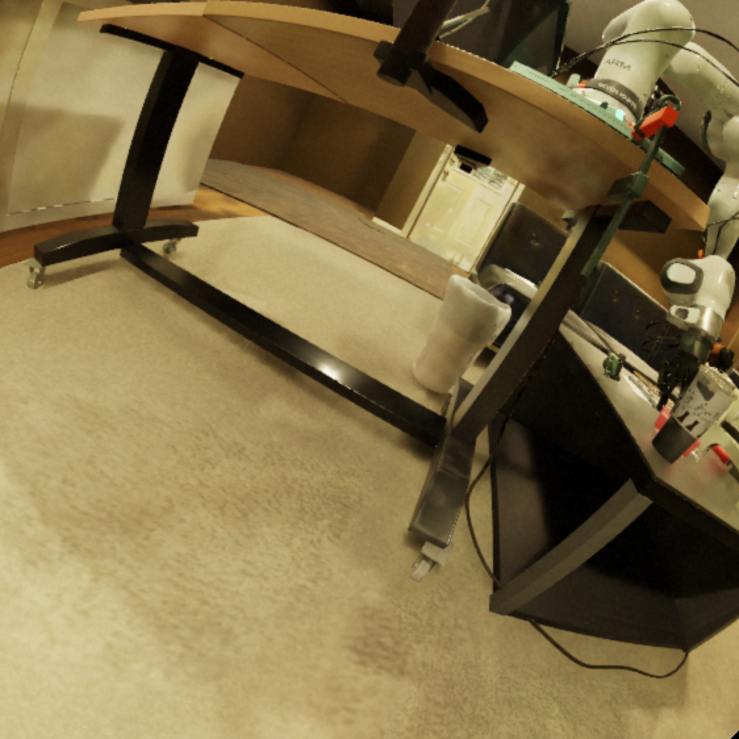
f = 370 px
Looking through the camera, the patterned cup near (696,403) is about 41.3 centimetres away.
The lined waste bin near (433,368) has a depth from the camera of 113.8 centimetres.
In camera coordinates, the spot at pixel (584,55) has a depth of 32.3 centimetres.
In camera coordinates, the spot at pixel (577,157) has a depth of 35.8 centimetres.
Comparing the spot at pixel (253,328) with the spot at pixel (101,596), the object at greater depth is the spot at pixel (253,328).
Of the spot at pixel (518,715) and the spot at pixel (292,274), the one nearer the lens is the spot at pixel (518,715).
